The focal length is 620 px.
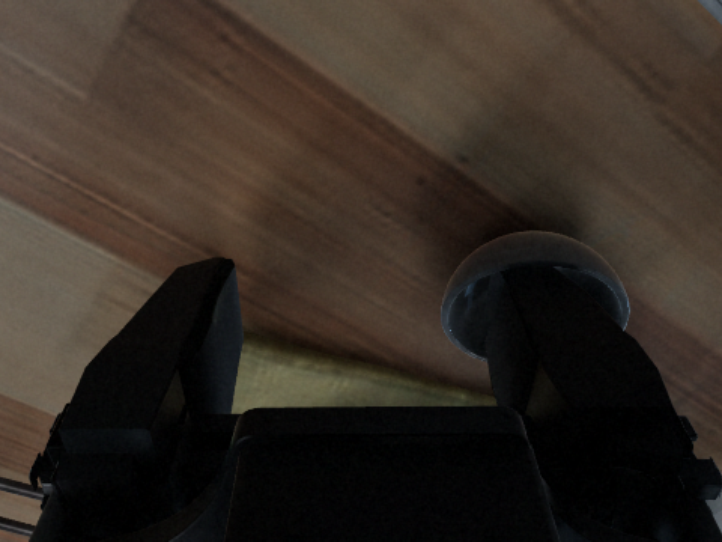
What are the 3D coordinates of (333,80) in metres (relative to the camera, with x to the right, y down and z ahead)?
(-0.005, -0.035, 0.114)

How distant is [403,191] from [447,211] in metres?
0.010

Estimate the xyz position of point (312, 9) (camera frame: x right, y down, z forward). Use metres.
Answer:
(-0.008, -0.045, 0.107)

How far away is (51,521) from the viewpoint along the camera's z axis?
0.279 feet

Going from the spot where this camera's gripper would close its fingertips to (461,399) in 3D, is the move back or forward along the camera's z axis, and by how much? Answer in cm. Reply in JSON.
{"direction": "forward", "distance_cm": 2.8}

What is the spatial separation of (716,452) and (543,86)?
0.126 m

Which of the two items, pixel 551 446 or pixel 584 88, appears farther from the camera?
pixel 584 88

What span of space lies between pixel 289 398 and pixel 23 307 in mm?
67

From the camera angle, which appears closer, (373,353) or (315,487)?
(315,487)

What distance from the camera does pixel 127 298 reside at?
0.143 metres

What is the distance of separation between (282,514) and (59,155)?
0.098 meters

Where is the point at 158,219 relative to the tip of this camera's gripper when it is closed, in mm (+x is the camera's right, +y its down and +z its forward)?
(-43, -17, 1)

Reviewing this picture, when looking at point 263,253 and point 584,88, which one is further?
point 263,253

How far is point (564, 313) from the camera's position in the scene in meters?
0.104

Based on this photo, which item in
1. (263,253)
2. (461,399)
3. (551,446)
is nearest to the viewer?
(551,446)

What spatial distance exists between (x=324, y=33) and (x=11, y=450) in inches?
5.79

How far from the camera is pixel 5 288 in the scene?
141 millimetres

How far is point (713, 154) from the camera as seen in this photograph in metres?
0.124

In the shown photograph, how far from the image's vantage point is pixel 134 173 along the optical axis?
0.409ft

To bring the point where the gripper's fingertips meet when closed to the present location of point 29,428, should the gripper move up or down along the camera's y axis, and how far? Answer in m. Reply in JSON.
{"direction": "down", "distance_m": 0.037}

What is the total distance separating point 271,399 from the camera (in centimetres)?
15.5

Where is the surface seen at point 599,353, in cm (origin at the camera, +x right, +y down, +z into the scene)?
(3.6, 1.2, 9.4)

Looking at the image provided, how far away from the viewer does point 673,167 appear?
4.94 inches

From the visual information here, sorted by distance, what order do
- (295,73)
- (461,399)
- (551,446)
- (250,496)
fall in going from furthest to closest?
(461,399) → (295,73) → (551,446) → (250,496)

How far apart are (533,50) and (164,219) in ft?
0.263

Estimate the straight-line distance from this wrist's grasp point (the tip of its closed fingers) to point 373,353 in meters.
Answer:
0.028

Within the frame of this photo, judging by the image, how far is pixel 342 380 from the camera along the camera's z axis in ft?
0.498
